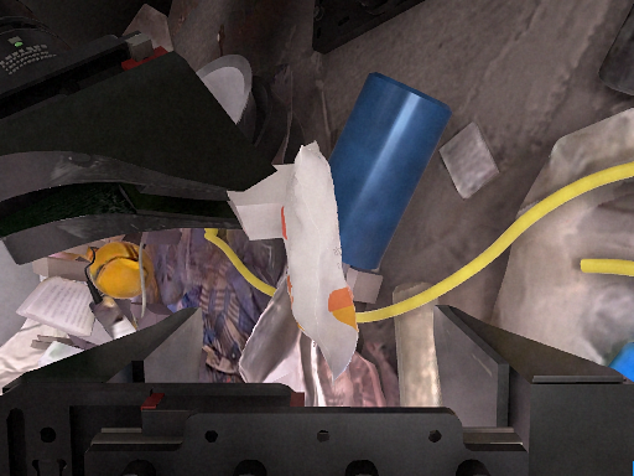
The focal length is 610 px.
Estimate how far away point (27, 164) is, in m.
0.233
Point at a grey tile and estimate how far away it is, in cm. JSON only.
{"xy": [468, 171], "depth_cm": 40.3}
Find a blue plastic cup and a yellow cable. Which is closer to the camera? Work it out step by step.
Blue plastic cup: pixel (372, 135), depth ≈ 39.8 cm
Yellow cable: pixel (509, 234), depth ≈ 32.2 cm
Comparison: 32.2 < 39.8
Closer: yellow cable
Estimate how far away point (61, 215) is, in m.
0.261
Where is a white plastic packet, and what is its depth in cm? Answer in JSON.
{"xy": [318, 289], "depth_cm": 22.6}
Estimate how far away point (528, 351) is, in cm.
14.8
